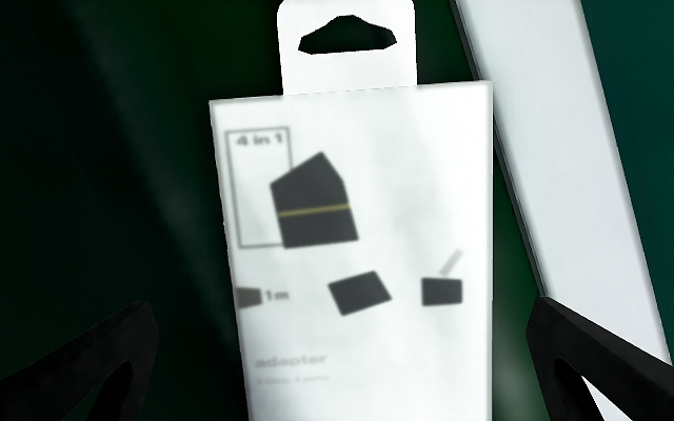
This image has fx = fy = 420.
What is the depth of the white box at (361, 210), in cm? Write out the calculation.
Actual span ≈ 9.4 cm
Opposite edges: (222, 210), (492, 210)
Apparent span = 492 − 222 = 270 px
Depth = focal length × actual span ÷ apparent span = 420 × 9.4 ÷ 270 = 14.6 cm
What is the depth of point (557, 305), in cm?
9.9
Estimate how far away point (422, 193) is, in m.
0.145
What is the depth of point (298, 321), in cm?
15.4
